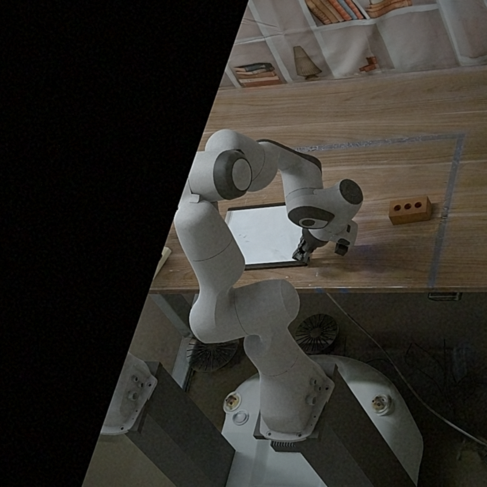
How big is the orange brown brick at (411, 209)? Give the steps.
Actual size ~ 11.0 cm
Endpoints: (388, 213), (431, 207)
Apparent size = sqrt((431 - 388)**2 + (213 - 207)**2) = 43 px
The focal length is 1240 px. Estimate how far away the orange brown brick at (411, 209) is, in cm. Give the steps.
Distance = focal length * actual size / apparent size = 1240 * 11.0 / 43 = 317.2 cm
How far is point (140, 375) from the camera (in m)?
3.192
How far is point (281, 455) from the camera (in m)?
3.584
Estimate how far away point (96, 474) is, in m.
4.255
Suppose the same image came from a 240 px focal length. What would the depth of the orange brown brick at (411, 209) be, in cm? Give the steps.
Distance = focal length * actual size / apparent size = 240 * 11.0 / 43 = 61.4 cm
